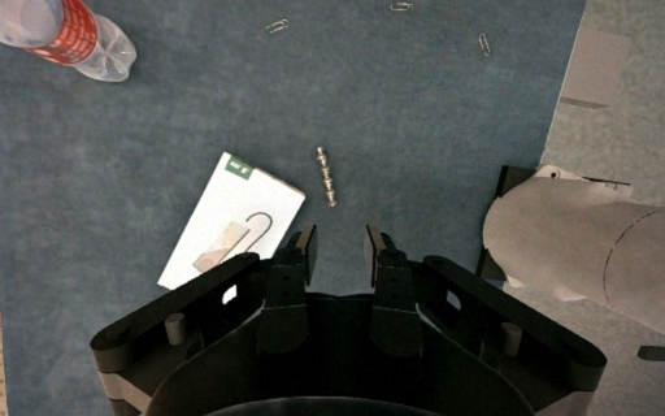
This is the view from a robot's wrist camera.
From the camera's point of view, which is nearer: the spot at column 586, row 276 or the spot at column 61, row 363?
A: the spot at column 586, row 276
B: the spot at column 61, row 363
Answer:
A
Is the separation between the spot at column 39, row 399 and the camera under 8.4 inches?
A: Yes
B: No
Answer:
B
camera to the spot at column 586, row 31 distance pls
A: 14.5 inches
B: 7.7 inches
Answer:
A
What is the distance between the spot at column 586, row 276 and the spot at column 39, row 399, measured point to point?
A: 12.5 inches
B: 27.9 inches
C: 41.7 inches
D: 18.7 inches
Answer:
B
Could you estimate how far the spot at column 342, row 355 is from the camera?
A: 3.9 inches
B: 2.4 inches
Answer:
B
